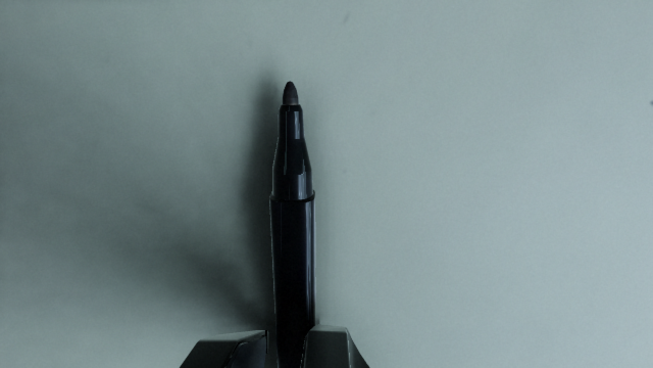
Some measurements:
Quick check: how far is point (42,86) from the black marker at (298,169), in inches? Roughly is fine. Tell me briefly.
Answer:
I get 2 in.
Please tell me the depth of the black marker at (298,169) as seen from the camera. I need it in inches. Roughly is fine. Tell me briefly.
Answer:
3 in from the camera.
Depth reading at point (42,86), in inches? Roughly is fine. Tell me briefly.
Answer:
It's 3 in away.
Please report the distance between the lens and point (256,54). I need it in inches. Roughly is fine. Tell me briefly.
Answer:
Looks like 3 in.
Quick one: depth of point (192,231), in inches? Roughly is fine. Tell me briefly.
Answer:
3 in or so.
